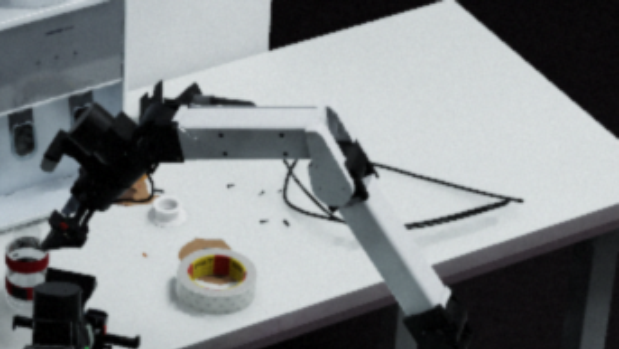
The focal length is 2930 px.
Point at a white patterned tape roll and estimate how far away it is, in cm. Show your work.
Pixel: (188, 266)
Endpoints: (177, 281), (256, 281)
Size in pixels = 256 - 177 = 79 px
True size ≈ 11.3 cm
Depth = focal length · true size / size in pixels = 2930 · 11.3 / 79 = 419.1 cm
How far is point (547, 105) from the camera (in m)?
4.619
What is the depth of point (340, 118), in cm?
385.8
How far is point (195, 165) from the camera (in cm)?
446.4
